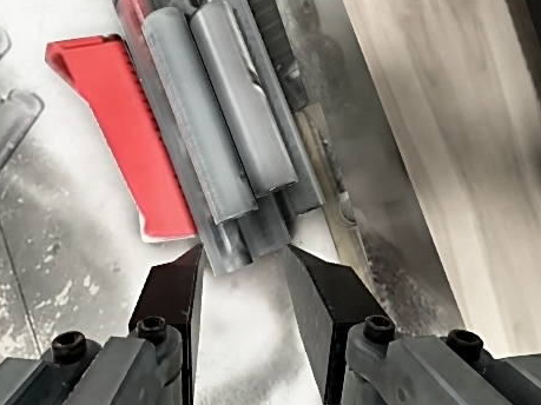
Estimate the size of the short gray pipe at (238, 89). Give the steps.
Real size ≈ 9.3 cm
Edges: (205, 4), (277, 190)
Size in the image = sqrt((277 - 205)^2 + (190 - 4)^2) = 199 px
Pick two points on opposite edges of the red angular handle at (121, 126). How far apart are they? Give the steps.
Real size ≈ 11.6 cm
Edges: (77, 38), (178, 238)
Size in the image = sqrt((178 - 77)^2 + (238 - 38)^2) = 224 px
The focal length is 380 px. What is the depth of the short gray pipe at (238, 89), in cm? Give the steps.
Depth = focal length * real size / size in the image = 380 * 9.3 / 199 = 17.8 cm
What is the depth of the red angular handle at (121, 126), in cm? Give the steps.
Depth = focal length * real size / size in the image = 380 * 11.6 / 224 = 19.7 cm
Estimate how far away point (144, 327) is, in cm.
6.4
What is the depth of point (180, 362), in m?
0.067
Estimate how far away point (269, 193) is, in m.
0.192
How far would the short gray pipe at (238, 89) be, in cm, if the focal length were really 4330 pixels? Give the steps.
Depth = focal length * real size / size in the image = 4330 * 9.3 / 199 = 202.4 cm
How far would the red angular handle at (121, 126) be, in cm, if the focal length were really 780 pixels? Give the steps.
Depth = focal length * real size / size in the image = 780 * 11.6 / 224 = 40.4 cm
